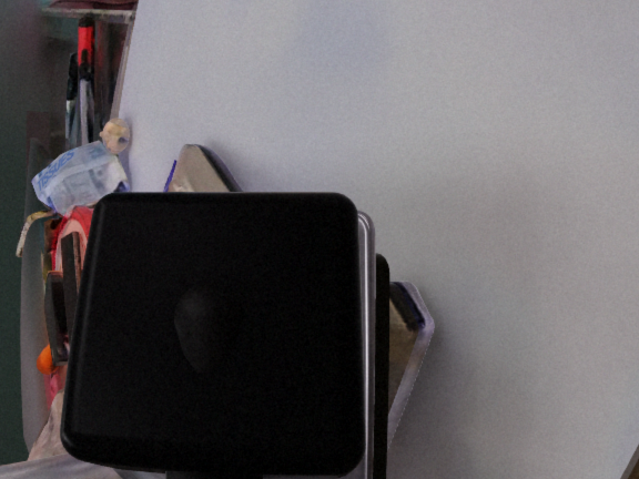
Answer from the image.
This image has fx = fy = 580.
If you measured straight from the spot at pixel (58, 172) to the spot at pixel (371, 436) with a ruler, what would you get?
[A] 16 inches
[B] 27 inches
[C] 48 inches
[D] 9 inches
[B] 27 inches
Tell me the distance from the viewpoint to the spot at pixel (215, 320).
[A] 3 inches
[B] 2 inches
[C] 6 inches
[A] 3 inches
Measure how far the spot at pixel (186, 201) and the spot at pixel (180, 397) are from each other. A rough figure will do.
1 inch
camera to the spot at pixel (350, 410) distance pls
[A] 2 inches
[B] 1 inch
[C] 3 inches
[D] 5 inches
[C] 3 inches
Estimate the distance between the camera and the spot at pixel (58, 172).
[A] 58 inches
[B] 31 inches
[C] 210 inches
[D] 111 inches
[B] 31 inches
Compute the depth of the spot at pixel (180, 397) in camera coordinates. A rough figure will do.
3 inches
